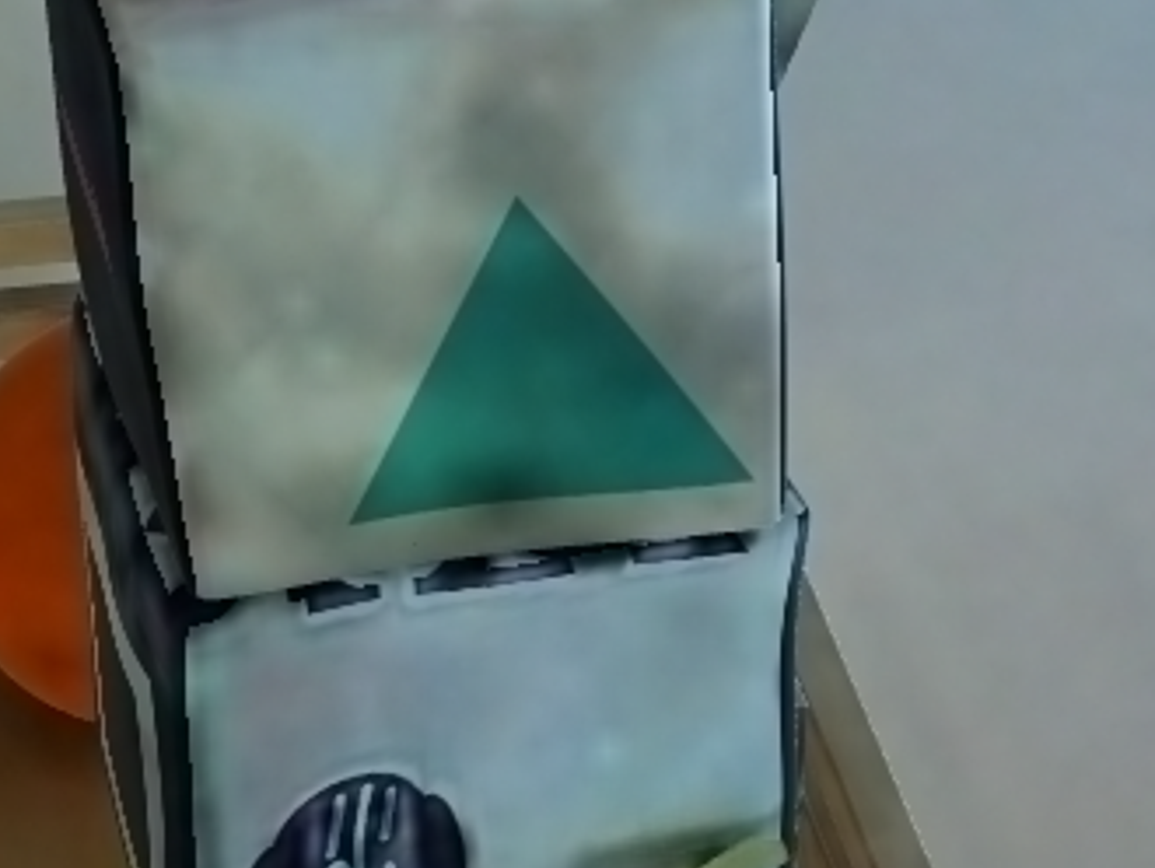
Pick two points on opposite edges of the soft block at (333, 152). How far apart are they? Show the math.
Physical size ≈ 8.6 cm
Endpoints: (66, 185), (776, 99)
Apparent size = sqrt((776 - 66)^2 + (185 - 99)^2) = 715 px
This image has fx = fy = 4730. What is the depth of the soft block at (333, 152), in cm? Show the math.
Depth = focal length * physical size / apparent size = 4730 * 8.6 / 715 = 56.9 cm
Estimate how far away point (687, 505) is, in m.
0.584
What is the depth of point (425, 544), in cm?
58.0
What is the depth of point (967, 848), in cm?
79.5
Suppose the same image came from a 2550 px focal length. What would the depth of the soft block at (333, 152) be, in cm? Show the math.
Depth = focal length * physical size / apparent size = 2550 * 8.6 / 715 = 30.7 cm
